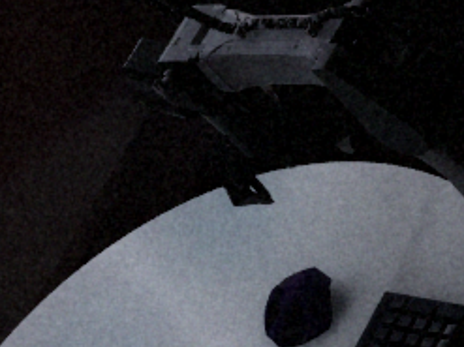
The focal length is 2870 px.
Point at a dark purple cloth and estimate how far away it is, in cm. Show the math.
Position in the image: (297, 299)
Edge pixels: (264, 307), (332, 307)
Span in the image = 332 − 264 = 68 px
Physical span ≈ 7.4 cm
Depth = focal length × physical span ÷ span in the image = 2870 × 7.4 ÷ 68 = 312.3 cm
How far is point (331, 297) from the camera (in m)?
3.01
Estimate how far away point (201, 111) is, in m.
2.66
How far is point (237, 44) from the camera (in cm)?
256.9
